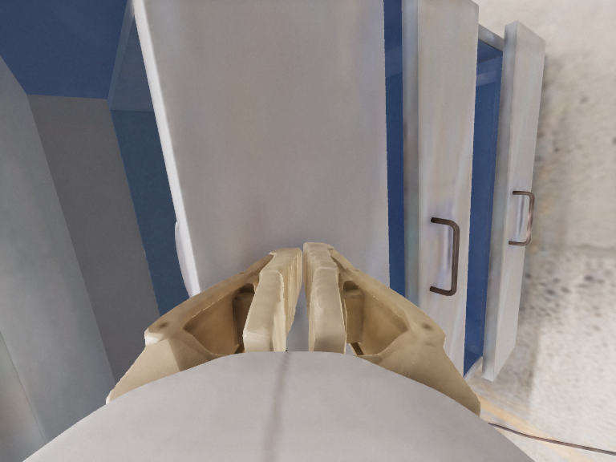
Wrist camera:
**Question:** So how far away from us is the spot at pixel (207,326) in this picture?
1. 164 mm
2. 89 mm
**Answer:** 2.

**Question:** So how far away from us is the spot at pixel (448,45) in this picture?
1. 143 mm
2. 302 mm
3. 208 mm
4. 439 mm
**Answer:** 2.

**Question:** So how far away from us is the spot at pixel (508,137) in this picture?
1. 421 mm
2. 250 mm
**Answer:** 1.

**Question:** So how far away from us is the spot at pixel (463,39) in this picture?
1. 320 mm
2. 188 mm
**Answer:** 1.

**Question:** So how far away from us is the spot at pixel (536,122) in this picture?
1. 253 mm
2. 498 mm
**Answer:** 2.

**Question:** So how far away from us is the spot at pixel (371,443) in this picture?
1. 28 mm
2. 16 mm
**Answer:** 1.

